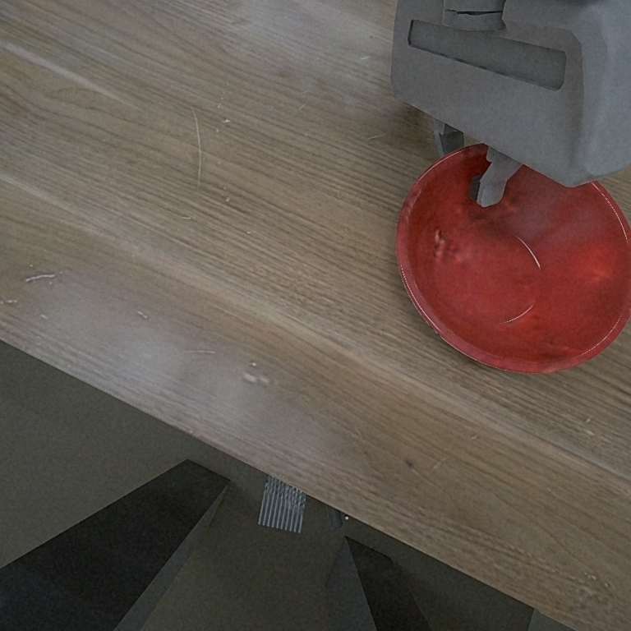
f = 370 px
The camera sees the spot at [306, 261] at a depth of 29.1 cm.
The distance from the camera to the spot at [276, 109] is 31.9 cm.
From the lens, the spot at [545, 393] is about 27.8 cm away.
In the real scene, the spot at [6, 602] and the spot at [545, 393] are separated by 53.0 cm, point to point.
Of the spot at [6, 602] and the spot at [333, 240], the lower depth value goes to the spot at [333, 240].
